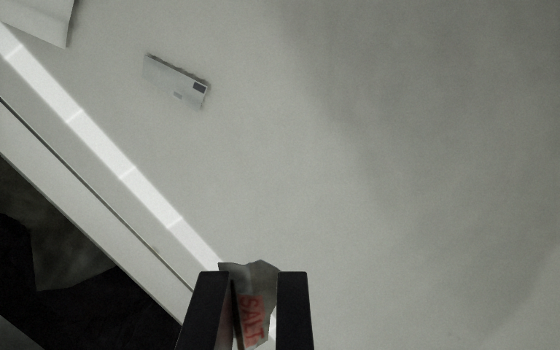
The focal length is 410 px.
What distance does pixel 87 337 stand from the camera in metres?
0.586

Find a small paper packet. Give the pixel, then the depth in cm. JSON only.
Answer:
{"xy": [251, 305], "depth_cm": 10.0}

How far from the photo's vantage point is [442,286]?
19.7cm

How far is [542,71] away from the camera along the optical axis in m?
0.157

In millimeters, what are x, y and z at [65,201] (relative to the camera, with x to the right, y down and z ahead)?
(-89, 11, 169)

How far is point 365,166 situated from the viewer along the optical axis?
6.70 inches

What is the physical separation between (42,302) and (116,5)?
0.547 m

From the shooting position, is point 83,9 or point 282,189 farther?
point 282,189

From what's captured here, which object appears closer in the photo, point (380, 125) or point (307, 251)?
point (380, 125)

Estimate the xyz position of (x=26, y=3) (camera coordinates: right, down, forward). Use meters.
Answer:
(-0.085, -0.057, 0.137)

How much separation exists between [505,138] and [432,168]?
31mm

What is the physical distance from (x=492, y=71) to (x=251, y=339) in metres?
0.131

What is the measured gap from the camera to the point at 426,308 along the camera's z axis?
202 millimetres

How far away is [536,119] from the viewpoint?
16.5 centimetres

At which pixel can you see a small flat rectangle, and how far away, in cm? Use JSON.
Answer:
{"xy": [170, 84], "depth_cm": 15.1}

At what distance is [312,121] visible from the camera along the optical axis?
0.530 feet

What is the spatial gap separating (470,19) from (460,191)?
70mm

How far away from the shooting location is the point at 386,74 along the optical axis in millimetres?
155

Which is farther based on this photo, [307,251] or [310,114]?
[307,251]
